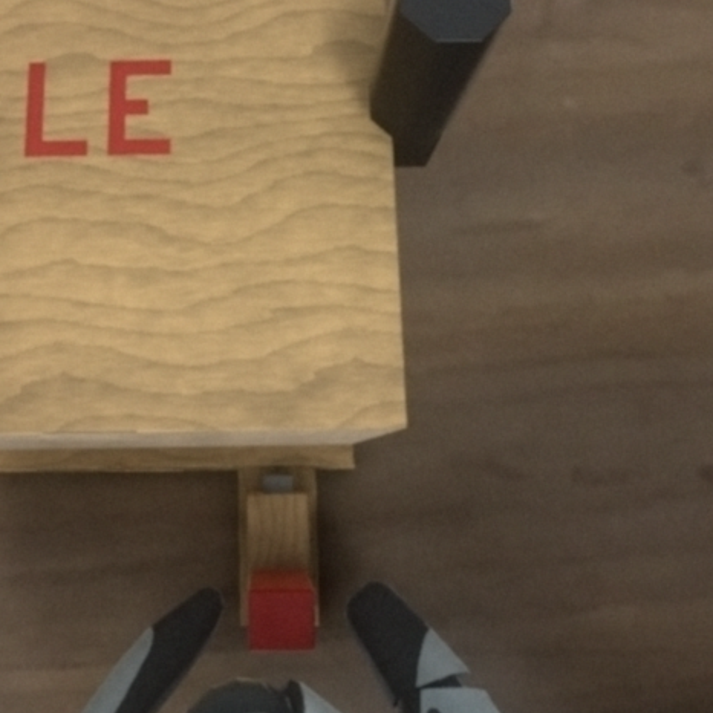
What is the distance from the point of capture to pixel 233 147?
4.35 inches

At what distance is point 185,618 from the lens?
10.7 centimetres

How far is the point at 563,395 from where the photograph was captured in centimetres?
19.6

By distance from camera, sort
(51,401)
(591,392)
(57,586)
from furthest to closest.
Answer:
(591,392), (57,586), (51,401)

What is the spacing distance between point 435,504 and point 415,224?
0.361ft

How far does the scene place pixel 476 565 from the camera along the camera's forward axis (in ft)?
0.572

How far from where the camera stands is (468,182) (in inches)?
8.31

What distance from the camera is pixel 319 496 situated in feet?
0.555

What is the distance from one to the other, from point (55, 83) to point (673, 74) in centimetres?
24.2

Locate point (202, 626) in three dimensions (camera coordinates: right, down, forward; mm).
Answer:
(-40, 70, 108)

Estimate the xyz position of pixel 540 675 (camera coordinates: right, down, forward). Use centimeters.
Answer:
(6.4, 11.5, 16.9)

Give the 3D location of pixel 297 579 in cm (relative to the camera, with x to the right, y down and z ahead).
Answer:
(-1.8, 6.6, 12.9)

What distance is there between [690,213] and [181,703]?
0.890 feet

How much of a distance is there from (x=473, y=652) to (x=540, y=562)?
0.134ft

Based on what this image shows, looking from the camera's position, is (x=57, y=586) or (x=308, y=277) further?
(x=57, y=586)

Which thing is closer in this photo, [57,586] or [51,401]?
[51,401]

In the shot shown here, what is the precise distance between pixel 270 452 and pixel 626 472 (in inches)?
5.27

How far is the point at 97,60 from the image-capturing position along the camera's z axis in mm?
110

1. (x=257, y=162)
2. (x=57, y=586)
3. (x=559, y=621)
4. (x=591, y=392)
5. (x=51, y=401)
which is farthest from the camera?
(x=591, y=392)

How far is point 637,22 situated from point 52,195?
251mm

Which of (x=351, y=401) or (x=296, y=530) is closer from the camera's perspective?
(x=351, y=401)

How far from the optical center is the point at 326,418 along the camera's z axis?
0.100 meters

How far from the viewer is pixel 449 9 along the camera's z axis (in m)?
0.096
